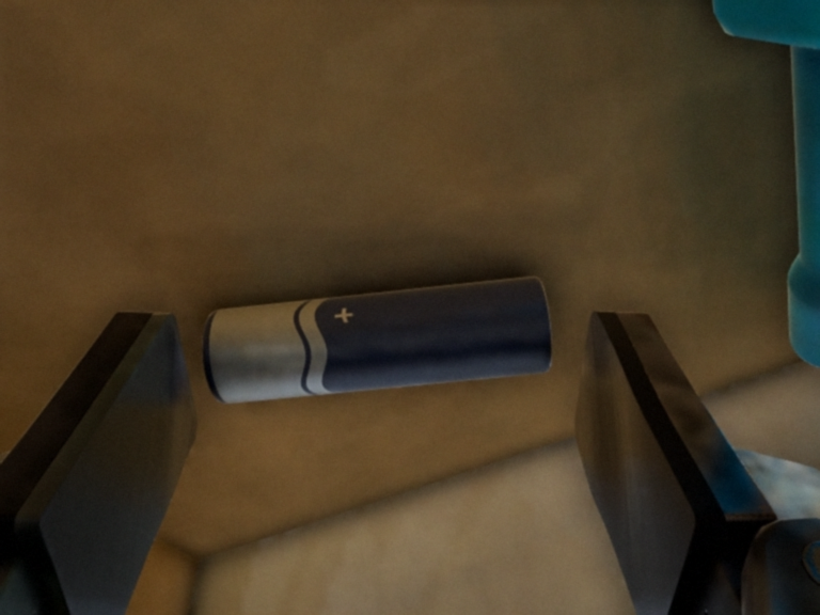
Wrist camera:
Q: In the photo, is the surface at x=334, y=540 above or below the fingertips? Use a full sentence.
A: In the photo, the surface at x=334, y=540 is below the fingertips.
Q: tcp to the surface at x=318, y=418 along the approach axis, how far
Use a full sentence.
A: Along the tool axis, the surface at x=318, y=418 sits beyond the tool tip by 1.5 centimeters.
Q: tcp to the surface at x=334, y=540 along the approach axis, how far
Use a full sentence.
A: Along the tool axis, the surface at x=334, y=540 sits beyond the tool tip by 1.8 centimeters.
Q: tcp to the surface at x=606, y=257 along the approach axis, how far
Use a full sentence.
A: Along the tool axis, the surface at x=606, y=257 sits beyond the tool tip by 0.7 centimeters.
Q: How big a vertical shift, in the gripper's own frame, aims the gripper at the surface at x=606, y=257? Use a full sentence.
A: In the wrist camera image, the vertical offset of the surface at x=606, y=257 from the gripper's pointing line is 1.2 centimeters up.
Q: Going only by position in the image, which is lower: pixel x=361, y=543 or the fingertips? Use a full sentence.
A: In the image, pixel x=361, y=543 appears lower than the fingertips.
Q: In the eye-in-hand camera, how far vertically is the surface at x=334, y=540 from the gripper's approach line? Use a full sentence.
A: The gripper-frame vertical offset from the gripper line to the surface at x=334, y=540 comes out to 6.0 centimeters down.
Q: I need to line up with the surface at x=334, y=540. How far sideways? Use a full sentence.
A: For the fingers to line up with the surface at x=334, y=540, the hand should shift 1.3 centimeters to the left.
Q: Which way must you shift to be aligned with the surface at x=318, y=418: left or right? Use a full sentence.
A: The side of the gripper that the surface at x=318, y=418 is on is the left.
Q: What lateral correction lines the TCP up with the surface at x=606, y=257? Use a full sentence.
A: For the fingers to line up with the surface at x=606, y=257, the hand should shift 3.2 centimeters to the right.
